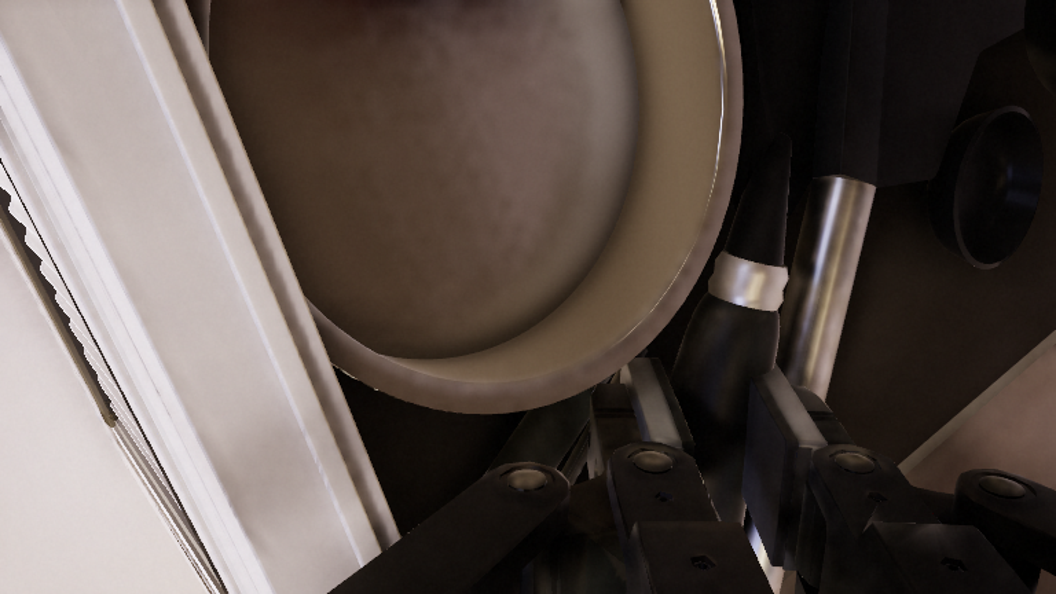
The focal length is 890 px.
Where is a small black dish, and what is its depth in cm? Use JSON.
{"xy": [985, 179], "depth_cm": 24.3}
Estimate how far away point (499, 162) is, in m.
0.147
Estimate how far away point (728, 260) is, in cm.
15.5
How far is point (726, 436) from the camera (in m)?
0.156
